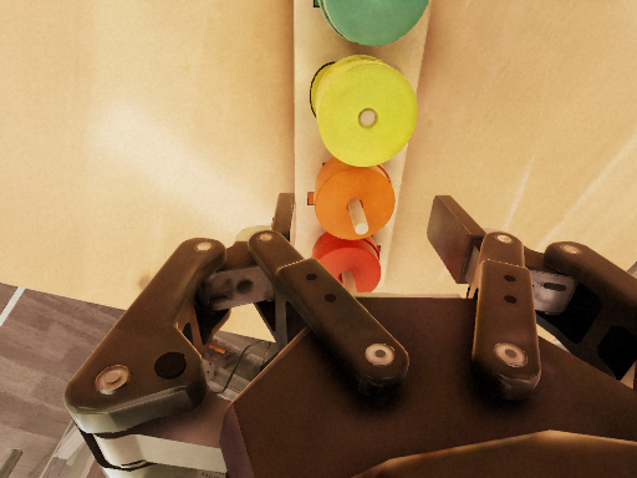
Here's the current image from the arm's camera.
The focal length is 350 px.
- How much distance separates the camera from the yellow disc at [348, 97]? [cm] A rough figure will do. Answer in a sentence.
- It's roughly 12 centimetres from the lens.
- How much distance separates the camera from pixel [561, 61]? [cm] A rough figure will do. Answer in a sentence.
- It's roughly 16 centimetres from the lens.
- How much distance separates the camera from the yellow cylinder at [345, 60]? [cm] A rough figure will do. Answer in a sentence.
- It's roughly 14 centimetres from the lens.
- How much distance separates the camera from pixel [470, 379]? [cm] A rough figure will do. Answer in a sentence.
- It's roughly 7 centimetres from the lens.
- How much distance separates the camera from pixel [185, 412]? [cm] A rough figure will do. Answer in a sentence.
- It's roughly 7 centimetres from the lens.
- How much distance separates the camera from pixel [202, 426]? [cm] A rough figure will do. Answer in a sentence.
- It's roughly 7 centimetres from the lens.
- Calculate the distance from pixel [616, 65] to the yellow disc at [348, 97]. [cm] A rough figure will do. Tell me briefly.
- Close to 14 centimetres.
